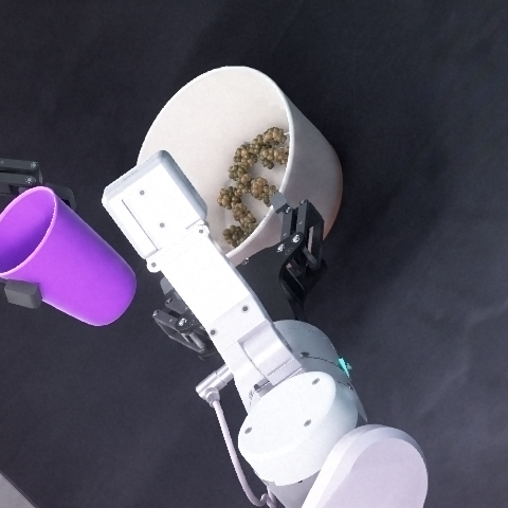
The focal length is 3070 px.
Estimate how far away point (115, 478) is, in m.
1.977
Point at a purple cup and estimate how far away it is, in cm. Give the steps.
Pixel: (25, 243)
Edges: (2, 213), (114, 320)
Size in pixels = sqrt((114 - 2)^2 + (320 - 213)^2) = 155 px
Real size: about 9.6 cm
Depth = focal length * real size / size in pixels = 3070 * 9.6 / 155 = 190.1 cm
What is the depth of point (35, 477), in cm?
202.7
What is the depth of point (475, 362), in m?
1.806
